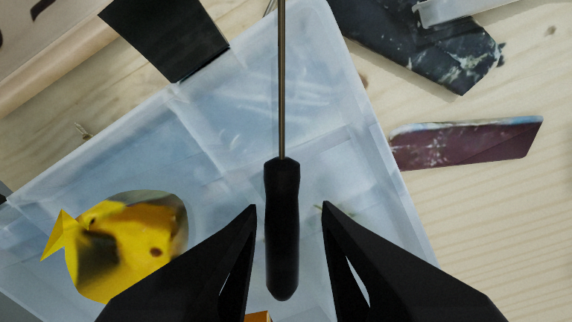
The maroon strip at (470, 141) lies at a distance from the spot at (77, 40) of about 26 cm.
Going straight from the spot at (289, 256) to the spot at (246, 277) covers 3 cm.
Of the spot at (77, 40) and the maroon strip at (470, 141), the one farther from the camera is the maroon strip at (470, 141).
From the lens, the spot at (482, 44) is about 12 cm away.
